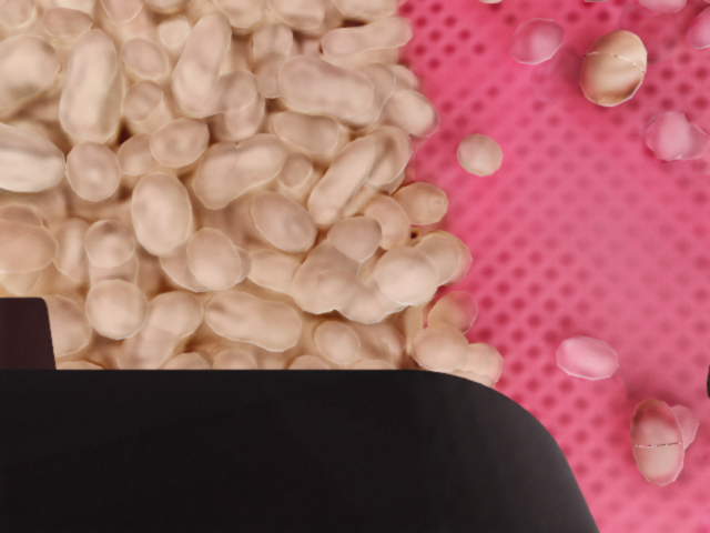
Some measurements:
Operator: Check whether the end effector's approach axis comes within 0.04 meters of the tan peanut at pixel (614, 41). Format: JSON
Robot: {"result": false}
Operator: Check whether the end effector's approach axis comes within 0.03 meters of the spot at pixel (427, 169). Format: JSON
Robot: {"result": true}
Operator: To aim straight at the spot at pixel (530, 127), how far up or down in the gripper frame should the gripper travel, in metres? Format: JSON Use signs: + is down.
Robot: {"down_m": -0.010}
